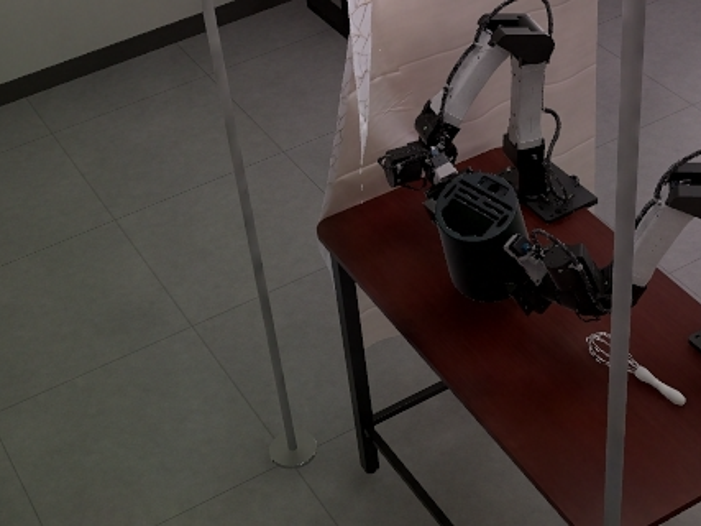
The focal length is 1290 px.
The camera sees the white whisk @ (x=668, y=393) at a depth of 2.2m.
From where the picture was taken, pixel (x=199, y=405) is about 3.4m away.
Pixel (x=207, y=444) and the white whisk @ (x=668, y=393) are 1.4m apart.
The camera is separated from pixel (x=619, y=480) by 1.7m.
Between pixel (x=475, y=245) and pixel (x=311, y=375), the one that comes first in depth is pixel (x=475, y=245).
